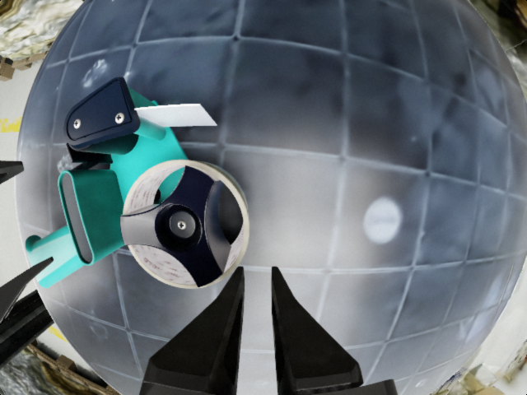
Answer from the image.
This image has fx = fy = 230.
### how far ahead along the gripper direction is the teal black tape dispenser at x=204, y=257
Around 11mm.

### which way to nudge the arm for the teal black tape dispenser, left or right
Left.

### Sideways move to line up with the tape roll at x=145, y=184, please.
Left: 77mm.

